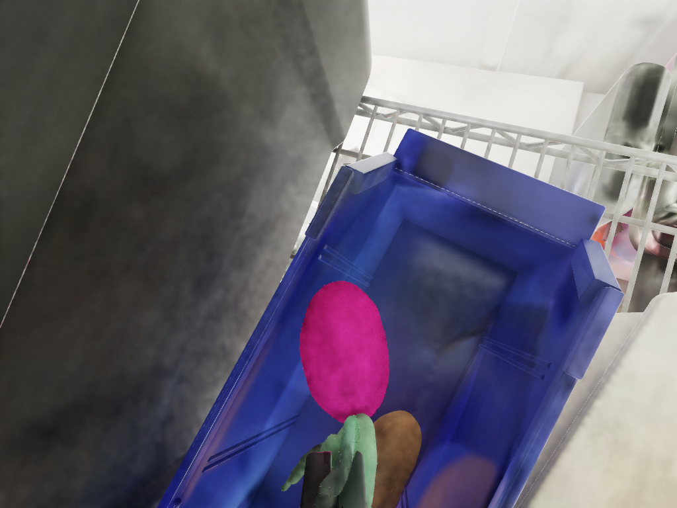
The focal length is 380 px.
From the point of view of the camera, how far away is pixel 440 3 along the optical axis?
855mm

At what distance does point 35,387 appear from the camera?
116mm

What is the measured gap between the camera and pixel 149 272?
148mm

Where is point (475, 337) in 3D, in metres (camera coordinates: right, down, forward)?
(0.102, 0.062, 0.280)

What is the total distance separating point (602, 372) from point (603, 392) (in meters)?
0.032

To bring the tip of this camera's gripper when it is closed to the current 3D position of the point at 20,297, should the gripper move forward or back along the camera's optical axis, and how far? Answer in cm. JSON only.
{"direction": "back", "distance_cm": 2.1}

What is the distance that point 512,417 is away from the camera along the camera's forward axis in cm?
17.4

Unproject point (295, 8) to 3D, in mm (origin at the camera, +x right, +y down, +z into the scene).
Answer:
(-19, -111, 171)

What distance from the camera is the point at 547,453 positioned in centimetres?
19.5

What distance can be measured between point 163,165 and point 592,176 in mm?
704

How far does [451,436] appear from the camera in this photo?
0.237 metres

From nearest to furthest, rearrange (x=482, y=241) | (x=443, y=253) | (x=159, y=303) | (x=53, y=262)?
(x=53, y=262)
(x=159, y=303)
(x=482, y=241)
(x=443, y=253)

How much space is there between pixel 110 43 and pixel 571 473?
21.6 centimetres

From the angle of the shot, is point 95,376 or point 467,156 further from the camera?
point 467,156

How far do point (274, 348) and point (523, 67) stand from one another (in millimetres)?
1077

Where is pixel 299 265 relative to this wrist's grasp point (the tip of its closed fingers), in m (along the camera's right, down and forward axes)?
(-0.018, -0.066, 0.060)

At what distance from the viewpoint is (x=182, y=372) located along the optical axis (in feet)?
0.667

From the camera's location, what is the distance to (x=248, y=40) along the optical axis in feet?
0.509

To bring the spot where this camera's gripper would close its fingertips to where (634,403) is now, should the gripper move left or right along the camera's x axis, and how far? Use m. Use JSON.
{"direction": "right", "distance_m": 0.129}

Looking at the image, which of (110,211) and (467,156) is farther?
(467,156)

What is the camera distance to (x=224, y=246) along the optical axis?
198 mm

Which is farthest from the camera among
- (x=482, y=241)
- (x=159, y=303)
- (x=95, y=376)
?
(x=482, y=241)

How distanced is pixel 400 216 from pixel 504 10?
0.792 metres

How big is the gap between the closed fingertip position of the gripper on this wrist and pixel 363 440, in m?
0.018

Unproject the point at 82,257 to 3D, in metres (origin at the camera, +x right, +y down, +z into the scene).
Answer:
(-0.078, 0.001, 0.115)

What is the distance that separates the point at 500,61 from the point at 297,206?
3.120 feet

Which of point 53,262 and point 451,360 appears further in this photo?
point 451,360
